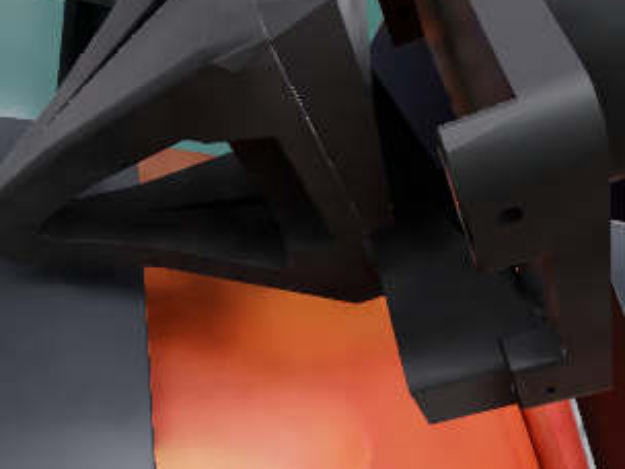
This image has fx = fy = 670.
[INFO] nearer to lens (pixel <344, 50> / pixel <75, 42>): pixel <344, 50>
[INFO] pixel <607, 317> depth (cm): 9
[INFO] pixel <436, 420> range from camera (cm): 11
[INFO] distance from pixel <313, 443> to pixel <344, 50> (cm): 12
